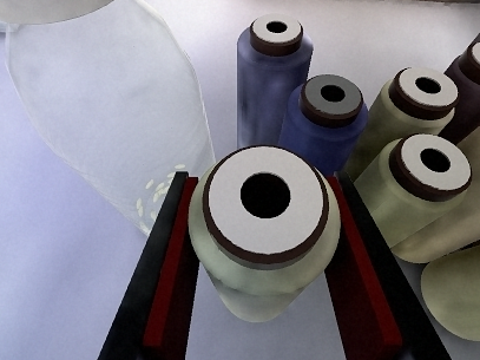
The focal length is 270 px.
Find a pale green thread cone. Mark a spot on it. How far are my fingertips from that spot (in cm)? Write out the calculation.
Where the fingertips would meet: pixel (260, 204), depth ≈ 8.5 cm
Pale green thread cone: pixel (264, 227), depth ≈ 5.3 cm
Forward = object depth - fingertip depth = 5.3 - 8.5 = -3.2 cm
Right of the fingertips ≈ -0.1 cm
Down from the fingertips ≈ -0.2 cm
Straight-line distance = √(forward² + right² + down²) = √((-3.2)² + (-0.1)² + (-0.2)²) = 3.2 cm
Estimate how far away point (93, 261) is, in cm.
19.6
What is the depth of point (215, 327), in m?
0.174
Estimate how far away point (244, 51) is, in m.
0.138
